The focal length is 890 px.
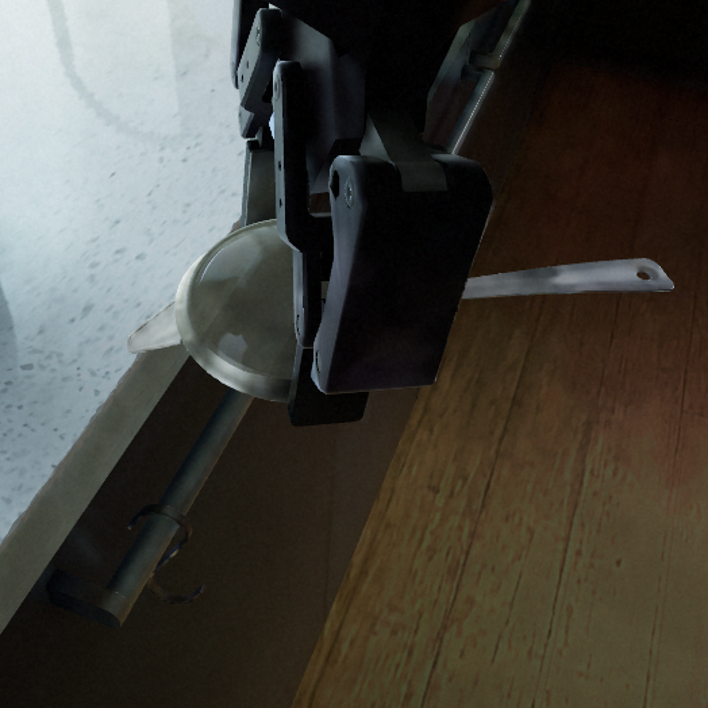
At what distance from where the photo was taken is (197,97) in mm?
483

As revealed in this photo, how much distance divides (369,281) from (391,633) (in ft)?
3.754

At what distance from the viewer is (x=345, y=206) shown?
17.5cm

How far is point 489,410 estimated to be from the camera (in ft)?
5.030

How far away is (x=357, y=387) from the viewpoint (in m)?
0.202

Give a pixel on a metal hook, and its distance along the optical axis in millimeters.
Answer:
(185, 523), 387 millimeters

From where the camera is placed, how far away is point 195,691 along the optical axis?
62.9 cm

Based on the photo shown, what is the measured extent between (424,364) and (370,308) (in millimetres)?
25

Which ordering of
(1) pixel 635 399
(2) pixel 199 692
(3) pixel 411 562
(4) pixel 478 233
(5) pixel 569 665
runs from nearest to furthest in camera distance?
(4) pixel 478 233 → (2) pixel 199 692 → (5) pixel 569 665 → (3) pixel 411 562 → (1) pixel 635 399

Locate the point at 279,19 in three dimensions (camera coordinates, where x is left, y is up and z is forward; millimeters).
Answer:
(19, 83, 218)

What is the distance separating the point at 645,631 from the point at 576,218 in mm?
933

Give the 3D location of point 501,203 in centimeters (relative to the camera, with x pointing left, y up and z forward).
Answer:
(-32.0, 32.6, 193.4)

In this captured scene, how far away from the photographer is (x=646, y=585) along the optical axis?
1.320 meters

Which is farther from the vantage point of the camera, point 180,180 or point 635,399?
point 635,399

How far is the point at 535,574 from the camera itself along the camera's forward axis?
1323mm

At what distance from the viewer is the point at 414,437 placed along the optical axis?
1486mm

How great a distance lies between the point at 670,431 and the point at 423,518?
46.4 centimetres

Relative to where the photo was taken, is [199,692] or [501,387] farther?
[501,387]
